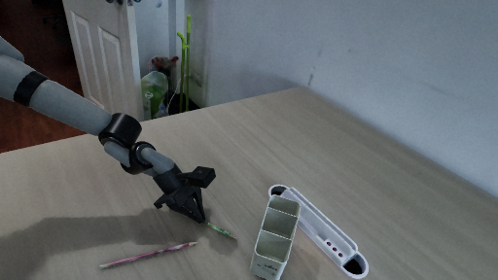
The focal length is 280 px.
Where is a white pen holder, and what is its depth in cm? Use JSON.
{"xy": [277, 207], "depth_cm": 58.6}
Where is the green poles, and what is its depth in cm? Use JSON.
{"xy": [182, 65], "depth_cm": 180.2}
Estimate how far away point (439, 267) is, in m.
0.624
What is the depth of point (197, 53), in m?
2.129
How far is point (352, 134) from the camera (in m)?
1.048
